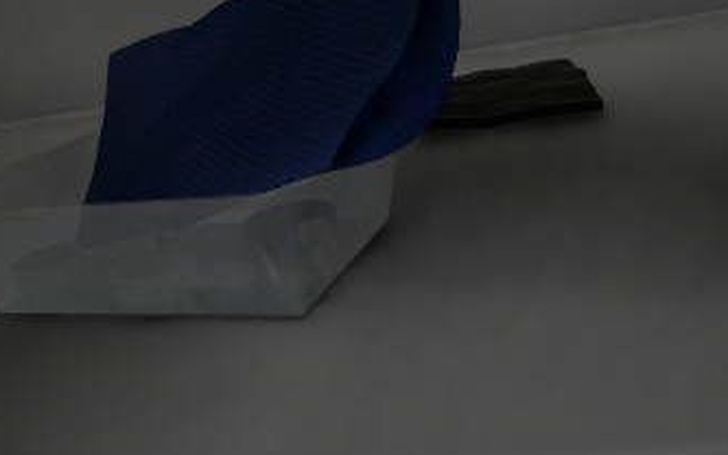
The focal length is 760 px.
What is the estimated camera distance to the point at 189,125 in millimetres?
309

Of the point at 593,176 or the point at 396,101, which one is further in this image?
the point at 593,176

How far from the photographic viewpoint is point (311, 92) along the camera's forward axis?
0.839ft

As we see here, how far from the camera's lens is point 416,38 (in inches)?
9.89

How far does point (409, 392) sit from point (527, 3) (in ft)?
1.799

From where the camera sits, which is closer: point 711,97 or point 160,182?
point 160,182

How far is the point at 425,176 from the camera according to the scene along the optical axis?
37.6 centimetres

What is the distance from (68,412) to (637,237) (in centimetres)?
19.3

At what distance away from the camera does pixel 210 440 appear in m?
0.196

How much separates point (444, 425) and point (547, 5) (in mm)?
564

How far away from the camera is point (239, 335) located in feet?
0.817

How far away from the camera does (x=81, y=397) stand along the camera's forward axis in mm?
230

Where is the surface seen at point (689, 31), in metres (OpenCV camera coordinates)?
(0.263, -0.158, 0.610)

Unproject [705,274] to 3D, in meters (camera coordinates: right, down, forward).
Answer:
(0.105, 0.014, 0.229)

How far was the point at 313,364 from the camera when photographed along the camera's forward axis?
223mm

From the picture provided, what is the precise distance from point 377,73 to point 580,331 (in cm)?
9.8

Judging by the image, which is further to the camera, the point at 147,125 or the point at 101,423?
the point at 147,125
